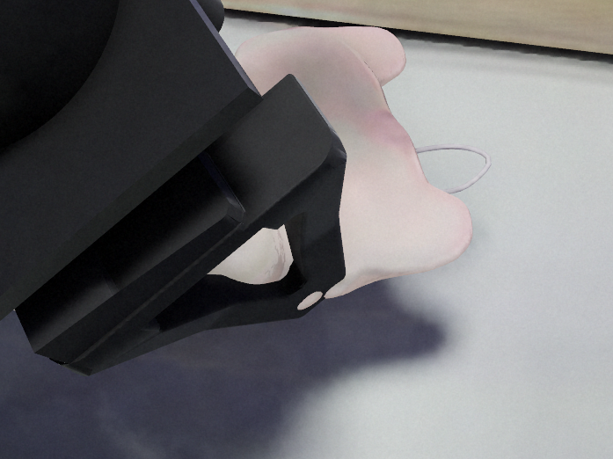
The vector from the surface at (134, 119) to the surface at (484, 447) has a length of 15 cm.
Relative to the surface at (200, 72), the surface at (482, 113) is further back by 18 cm.
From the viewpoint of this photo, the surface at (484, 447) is 52 cm away.
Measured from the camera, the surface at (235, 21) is 59 cm away.
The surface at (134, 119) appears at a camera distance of 40 cm.
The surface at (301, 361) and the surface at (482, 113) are 9 cm apart.
